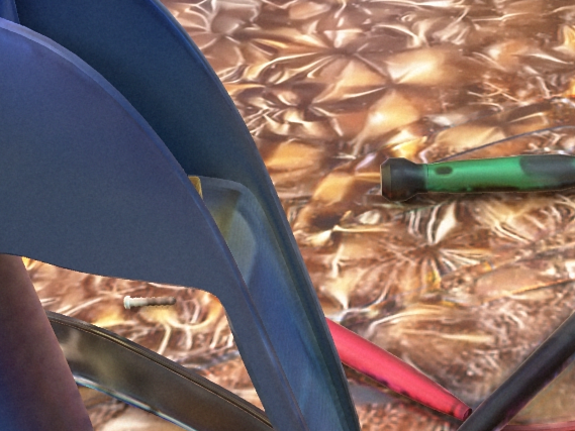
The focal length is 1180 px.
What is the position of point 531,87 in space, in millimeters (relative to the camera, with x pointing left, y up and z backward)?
(-120, 63, -591)

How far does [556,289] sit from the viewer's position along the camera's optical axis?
0.46m

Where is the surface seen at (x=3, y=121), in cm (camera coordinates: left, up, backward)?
(4.2, 1.4, -17.3)

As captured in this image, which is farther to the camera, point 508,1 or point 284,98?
point 508,1

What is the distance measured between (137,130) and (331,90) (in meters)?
0.44

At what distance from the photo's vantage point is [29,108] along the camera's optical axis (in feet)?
0.56

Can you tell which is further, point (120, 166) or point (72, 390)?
point (72, 390)

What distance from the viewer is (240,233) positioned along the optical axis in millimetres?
203

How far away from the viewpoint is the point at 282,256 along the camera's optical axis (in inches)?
8.62

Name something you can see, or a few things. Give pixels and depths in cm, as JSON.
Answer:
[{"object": "black test probe", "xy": [511, 396], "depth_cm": 39.4}, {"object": "red test probe", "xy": [416, 391], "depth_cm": 40.8}, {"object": "green screwdriver", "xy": [444, 176], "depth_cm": 50.7}]

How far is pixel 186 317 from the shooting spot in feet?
1.52

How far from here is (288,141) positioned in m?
0.57

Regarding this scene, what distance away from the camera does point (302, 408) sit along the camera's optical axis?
0.22 metres

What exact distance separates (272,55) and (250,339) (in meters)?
0.47

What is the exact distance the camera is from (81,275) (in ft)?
1.61

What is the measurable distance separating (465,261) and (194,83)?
11.60 inches

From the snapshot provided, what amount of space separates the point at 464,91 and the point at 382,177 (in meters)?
0.11

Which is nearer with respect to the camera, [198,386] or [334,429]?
[334,429]
